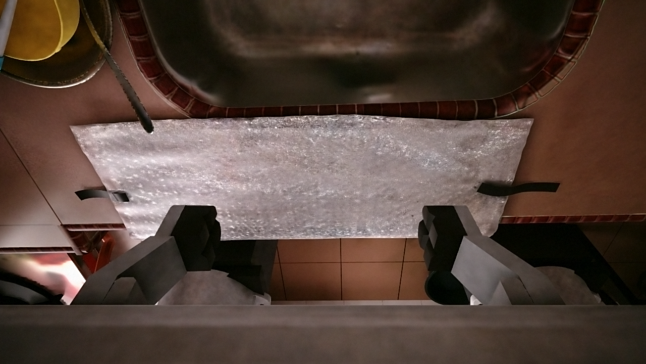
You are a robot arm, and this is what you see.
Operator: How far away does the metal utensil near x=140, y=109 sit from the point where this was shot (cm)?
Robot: 31.4
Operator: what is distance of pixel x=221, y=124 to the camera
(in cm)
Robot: 37.1
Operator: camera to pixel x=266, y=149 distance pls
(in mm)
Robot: 389
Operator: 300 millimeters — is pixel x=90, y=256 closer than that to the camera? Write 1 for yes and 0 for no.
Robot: 0
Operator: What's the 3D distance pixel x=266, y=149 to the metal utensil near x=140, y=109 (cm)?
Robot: 13.1
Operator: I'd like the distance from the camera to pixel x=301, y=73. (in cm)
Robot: 43.7
